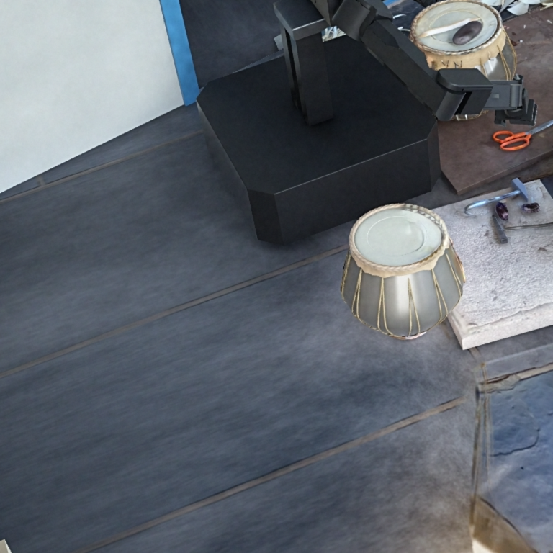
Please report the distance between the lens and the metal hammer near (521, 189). About 3.94 m.
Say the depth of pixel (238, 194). About 4.06 m.
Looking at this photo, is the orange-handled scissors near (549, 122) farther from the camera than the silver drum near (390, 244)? Yes.
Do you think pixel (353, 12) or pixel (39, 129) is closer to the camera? Pixel (353, 12).
